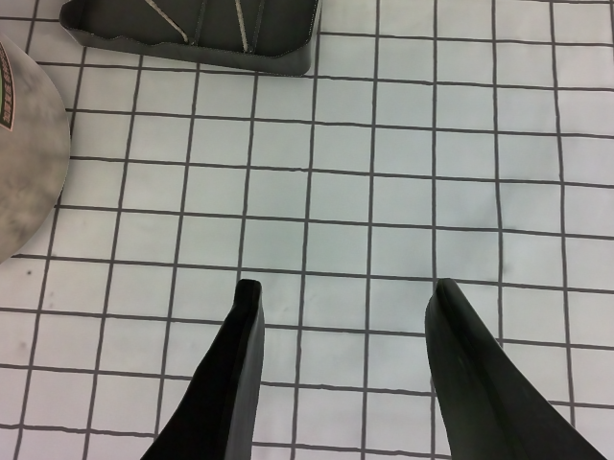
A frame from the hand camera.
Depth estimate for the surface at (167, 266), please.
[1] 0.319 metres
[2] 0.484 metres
1
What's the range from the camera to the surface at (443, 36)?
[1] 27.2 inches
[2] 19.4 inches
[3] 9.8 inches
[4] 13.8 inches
4
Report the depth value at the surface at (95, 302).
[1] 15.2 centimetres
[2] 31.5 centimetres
2
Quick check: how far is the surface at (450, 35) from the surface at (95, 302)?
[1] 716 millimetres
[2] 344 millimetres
2
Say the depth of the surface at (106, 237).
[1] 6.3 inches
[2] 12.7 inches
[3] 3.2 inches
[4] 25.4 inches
2
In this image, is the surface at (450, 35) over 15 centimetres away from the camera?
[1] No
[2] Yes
2
